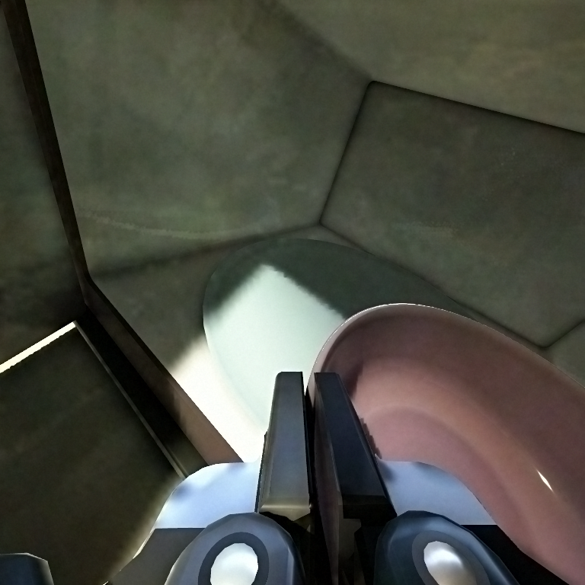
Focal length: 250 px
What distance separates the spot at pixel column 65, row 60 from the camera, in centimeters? The depth is 13.2 centimeters.
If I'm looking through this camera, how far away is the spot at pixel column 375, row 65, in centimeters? Estimated at 26.3 centimeters.
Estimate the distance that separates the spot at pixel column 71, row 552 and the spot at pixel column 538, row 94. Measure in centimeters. Just about 41.7 centimeters.
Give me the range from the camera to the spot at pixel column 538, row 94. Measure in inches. Depth: 7.3 inches.
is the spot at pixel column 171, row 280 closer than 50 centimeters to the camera Yep.
